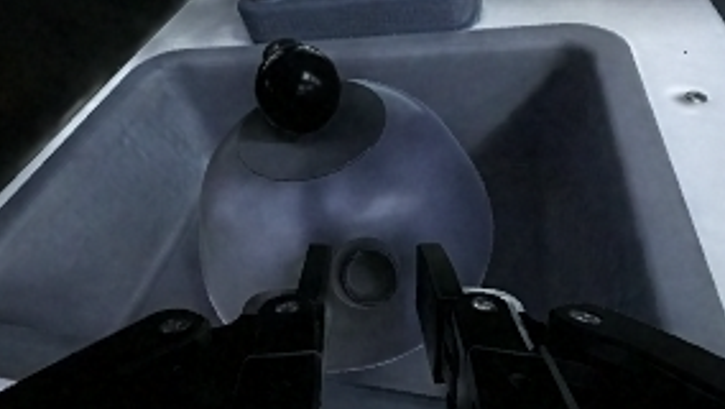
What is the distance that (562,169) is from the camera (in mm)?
200

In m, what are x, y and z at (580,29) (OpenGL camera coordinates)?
(0.097, 0.078, -0.192)

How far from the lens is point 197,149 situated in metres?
0.275

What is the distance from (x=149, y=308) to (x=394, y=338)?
14.1cm

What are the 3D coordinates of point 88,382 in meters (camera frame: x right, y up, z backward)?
(-0.040, -0.026, -0.063)

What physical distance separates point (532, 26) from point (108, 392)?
210mm

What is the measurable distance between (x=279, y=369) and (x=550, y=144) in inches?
8.02

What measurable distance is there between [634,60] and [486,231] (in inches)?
3.52

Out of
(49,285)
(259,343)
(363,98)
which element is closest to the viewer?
(259,343)

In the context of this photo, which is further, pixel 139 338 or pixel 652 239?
pixel 652 239

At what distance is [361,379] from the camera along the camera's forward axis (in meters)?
0.183

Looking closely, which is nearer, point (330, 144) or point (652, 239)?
point (652, 239)

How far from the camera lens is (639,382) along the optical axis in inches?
2.95

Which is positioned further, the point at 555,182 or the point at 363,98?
the point at 555,182

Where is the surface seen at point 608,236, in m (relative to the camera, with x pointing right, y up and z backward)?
(0.078, -0.010, -0.140)

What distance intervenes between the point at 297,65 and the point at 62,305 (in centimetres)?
15.5

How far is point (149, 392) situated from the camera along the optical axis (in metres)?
0.081

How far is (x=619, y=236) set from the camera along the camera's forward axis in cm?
13.2

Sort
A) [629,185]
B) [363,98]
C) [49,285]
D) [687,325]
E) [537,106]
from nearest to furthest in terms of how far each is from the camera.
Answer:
[687,325] → [629,185] → [363,98] → [49,285] → [537,106]

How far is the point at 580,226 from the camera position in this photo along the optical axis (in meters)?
0.168

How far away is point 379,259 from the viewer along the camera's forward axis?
0.430 ft

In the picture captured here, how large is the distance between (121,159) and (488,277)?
19.3 centimetres

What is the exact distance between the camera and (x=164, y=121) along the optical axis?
249mm
